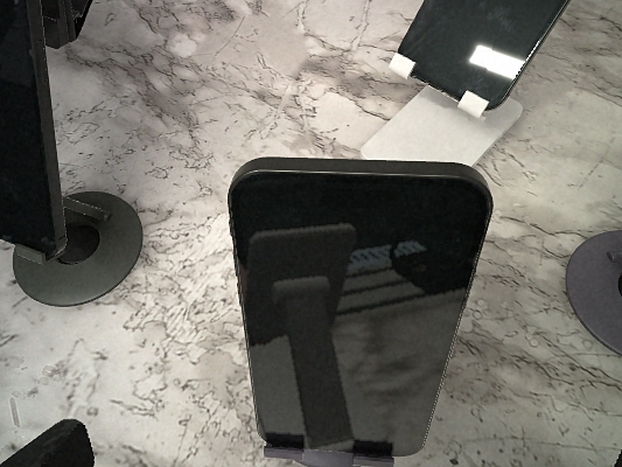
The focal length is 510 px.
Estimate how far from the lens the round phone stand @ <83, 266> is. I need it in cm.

31.5 cm.

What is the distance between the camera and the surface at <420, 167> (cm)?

13.3 cm, roughly.

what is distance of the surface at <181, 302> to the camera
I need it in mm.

That's 309 mm.

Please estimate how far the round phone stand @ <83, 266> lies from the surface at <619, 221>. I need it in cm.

I get 33.9 cm.

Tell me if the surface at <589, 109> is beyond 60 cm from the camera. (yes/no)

no

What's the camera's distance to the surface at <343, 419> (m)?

Roughly 0.207 m from the viewpoint.

